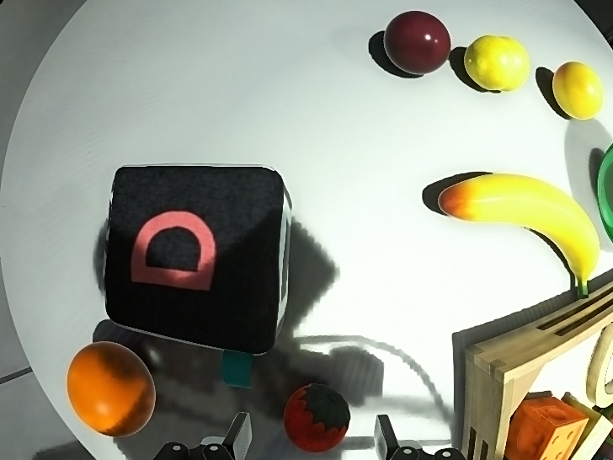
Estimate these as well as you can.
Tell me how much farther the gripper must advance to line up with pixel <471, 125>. ~0.019 metres
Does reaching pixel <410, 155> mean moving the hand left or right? right
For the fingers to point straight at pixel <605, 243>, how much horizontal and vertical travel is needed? 0.304 metres to the right, 0.114 metres up
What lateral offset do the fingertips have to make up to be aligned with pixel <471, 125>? 0.124 metres to the right
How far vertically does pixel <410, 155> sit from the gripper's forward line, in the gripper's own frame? 0.177 metres up
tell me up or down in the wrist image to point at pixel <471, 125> up
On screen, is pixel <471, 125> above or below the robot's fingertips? above
